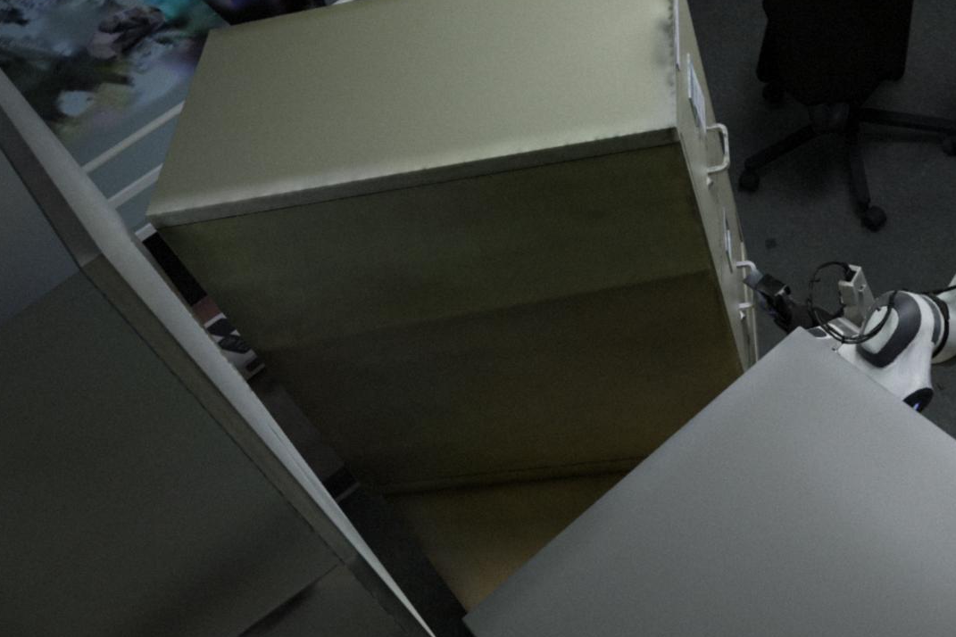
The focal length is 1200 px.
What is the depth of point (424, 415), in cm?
193.2
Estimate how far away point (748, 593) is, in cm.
112.4
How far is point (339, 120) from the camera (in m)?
1.593
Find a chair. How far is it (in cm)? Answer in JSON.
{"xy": [848, 45], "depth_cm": 302.0}
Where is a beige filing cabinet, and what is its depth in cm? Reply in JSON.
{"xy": [373, 245], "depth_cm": 160.6}
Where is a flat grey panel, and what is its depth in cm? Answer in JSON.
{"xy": [177, 352], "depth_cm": 92.4}
